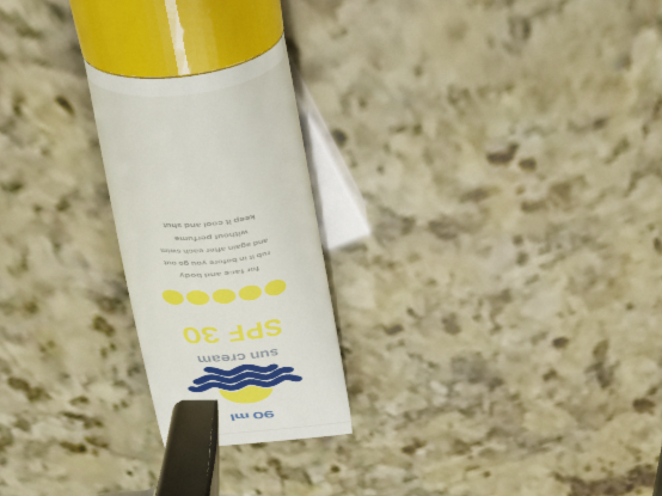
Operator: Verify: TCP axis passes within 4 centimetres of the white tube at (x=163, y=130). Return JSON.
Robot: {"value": false}
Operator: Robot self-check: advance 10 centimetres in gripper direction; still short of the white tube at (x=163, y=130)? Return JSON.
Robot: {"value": false}
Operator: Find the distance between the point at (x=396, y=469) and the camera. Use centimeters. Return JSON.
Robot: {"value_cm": 32.2}
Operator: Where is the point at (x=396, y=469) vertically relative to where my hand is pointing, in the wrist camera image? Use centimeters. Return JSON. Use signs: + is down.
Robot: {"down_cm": 7.5}
